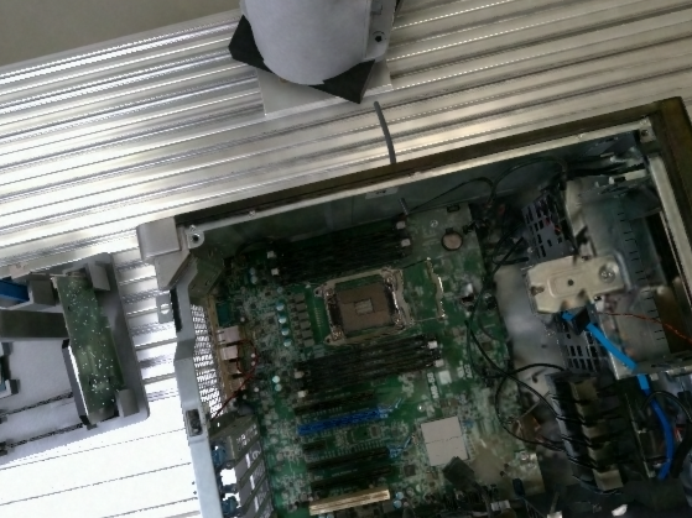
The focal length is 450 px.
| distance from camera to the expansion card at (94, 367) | 460 mm |
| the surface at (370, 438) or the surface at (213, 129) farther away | The surface at (213, 129) |
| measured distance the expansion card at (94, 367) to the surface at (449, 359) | 384 mm |
